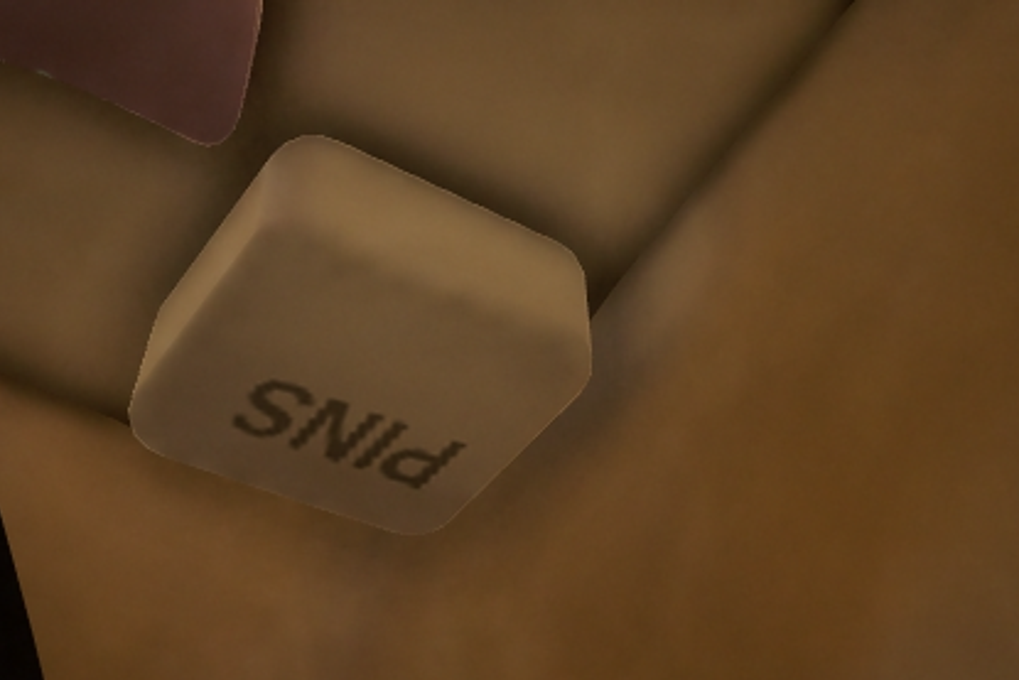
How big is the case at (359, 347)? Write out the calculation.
True size ≈ 4.4 cm
Endpoints: (189, 269), (540, 431)
Size in pixels = √((540 - 189)² + (431 - 269)²) = 387 px
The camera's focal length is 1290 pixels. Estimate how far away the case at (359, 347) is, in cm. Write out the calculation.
Distance = focal length × true size / size in pixels = 1290 × 4.4 / 387 = 14.7 cm
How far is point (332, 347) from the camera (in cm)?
14.0
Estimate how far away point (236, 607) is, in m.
0.167
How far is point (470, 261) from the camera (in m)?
0.143
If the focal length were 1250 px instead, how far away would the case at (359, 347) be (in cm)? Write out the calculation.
Distance = focal length × true size / size in pixels = 1250 × 4.4 / 387 = 14.2 cm
